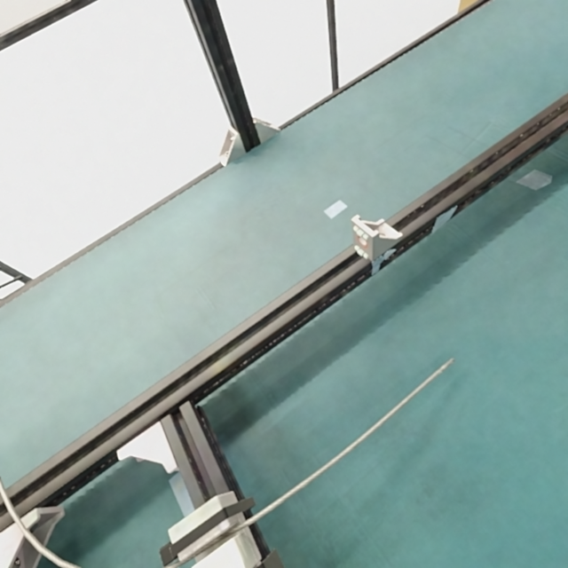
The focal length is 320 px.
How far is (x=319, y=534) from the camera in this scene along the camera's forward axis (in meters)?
0.178

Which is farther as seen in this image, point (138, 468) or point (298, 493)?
point (138, 468)

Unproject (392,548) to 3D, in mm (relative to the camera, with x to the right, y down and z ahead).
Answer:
(57, 139, 170)

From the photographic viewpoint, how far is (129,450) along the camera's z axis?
18.4 centimetres

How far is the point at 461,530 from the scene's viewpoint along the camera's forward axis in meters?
0.168

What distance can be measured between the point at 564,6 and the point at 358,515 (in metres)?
0.543

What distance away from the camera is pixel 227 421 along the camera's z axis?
8.56 inches

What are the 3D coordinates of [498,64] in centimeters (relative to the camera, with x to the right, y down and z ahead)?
(22.2, -22.8, 33.3)

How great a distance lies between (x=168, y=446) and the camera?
180 millimetres

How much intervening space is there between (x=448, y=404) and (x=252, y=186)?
0.248 m

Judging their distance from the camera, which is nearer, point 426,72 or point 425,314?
point 425,314

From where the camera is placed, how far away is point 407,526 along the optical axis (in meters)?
0.173

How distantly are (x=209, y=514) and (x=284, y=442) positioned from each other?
0.239 feet

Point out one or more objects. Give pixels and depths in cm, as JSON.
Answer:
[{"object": "wire", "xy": [188, 558], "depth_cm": 13.8}, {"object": "white bracket", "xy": [381, 240], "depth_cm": 19.5}]

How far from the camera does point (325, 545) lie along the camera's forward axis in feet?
0.577

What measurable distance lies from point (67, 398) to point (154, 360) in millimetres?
73

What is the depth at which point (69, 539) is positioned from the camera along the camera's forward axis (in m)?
0.202

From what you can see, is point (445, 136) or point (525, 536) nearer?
point (525, 536)
